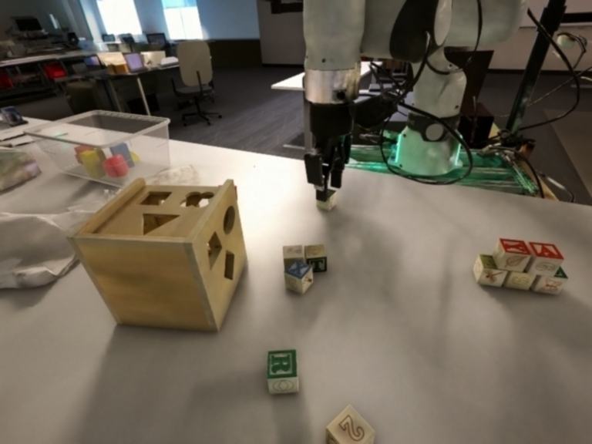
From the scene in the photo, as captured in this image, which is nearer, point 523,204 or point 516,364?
point 516,364

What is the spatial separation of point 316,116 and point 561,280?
0.407 m

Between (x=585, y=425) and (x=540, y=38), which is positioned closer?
(x=585, y=425)

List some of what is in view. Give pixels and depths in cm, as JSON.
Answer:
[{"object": "lone letter block", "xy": [282, 381], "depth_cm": 30.5}, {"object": "blue topped letter block", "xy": [295, 280], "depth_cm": 41.7}, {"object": "clear plastic bin", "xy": [82, 135], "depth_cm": 85.7}, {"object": "wooden shape sorter cube", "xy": [126, 263], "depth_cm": 33.1}]

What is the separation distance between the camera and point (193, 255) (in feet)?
1.022

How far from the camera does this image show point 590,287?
1.365ft

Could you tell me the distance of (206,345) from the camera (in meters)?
0.368

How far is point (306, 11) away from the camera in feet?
1.392

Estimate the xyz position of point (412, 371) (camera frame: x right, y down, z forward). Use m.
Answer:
(0.125, 0.162, 0.331)

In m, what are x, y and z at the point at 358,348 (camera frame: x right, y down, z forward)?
(0.073, 0.147, 0.356)

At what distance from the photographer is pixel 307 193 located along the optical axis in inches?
26.02

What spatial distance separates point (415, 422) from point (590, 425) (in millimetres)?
158

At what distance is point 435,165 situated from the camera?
763 mm

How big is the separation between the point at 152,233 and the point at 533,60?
39.20 inches

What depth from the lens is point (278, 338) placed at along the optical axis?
0.372 metres

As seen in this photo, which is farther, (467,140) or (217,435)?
(467,140)

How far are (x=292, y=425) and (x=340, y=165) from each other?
0.432 meters

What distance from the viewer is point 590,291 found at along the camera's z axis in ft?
1.344
